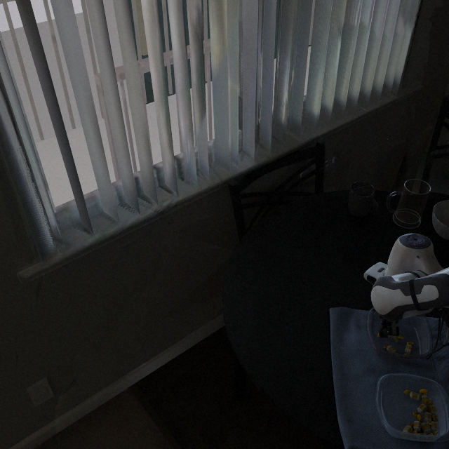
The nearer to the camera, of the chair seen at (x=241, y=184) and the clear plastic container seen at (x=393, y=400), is the clear plastic container.
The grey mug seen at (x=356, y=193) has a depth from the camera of 1.83 meters.
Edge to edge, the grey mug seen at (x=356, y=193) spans 0.09 meters.
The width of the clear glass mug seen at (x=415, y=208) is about 0.13 meters.
